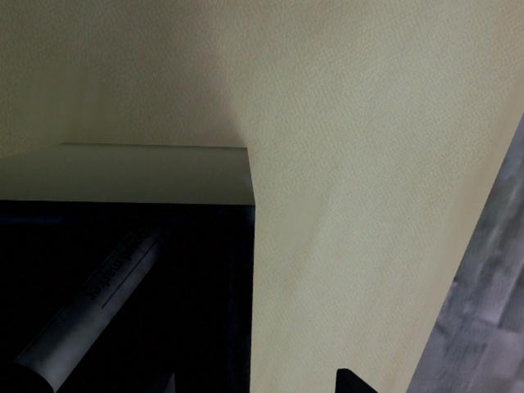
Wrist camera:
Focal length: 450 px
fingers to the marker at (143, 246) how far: about 9 cm
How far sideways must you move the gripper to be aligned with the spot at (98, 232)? 8 cm left
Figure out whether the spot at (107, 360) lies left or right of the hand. left
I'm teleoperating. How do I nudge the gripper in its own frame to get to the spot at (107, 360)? 6 cm left, 4 cm down, 6 cm forward
